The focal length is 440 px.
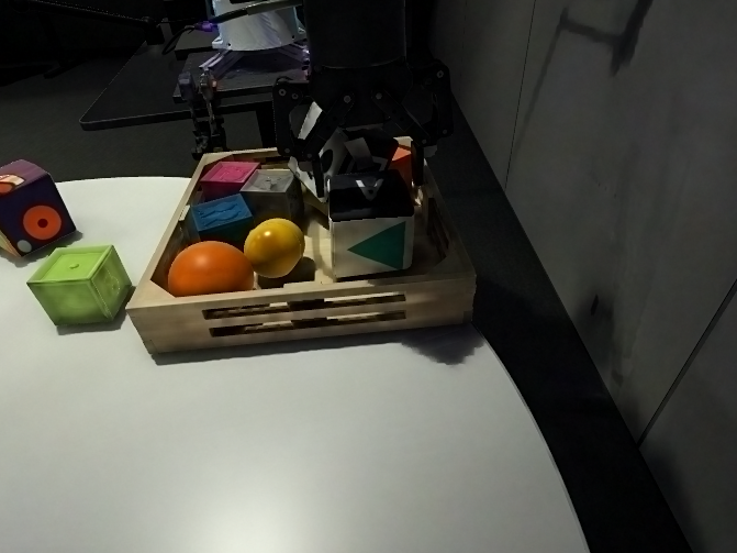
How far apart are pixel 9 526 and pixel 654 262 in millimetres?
1090

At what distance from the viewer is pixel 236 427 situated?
12.62 inches

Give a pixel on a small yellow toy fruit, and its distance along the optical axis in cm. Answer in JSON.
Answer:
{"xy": [279, 238], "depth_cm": 40.5}

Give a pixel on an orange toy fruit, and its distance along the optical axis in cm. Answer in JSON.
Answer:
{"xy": [212, 262], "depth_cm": 36.2}

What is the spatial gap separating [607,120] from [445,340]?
3.303 ft

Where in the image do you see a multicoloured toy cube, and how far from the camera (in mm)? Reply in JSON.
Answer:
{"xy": [9, 219], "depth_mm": 475}

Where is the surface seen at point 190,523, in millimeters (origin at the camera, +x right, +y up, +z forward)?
(-108, -150, 271)

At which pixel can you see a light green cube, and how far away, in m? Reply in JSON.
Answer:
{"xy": [85, 271], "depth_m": 0.396}

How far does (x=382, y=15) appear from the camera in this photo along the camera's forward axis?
0.299m

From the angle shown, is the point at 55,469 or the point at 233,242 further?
the point at 233,242

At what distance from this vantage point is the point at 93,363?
14.74 inches

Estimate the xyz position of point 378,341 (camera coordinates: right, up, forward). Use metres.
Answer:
(0.008, -0.055, 0.378)

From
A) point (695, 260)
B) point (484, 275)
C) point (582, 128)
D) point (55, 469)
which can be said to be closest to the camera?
point (55, 469)

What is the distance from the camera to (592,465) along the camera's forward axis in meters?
1.036

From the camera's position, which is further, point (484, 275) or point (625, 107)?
point (484, 275)

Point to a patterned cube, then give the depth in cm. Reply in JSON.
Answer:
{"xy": [360, 217], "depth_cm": 38.3}

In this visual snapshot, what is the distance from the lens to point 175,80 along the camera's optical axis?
34.44 inches

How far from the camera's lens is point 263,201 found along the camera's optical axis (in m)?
0.489

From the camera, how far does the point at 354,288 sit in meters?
0.352

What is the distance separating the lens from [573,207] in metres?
1.316

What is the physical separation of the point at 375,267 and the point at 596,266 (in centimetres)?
98.4

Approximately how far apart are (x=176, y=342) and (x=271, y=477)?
149 millimetres
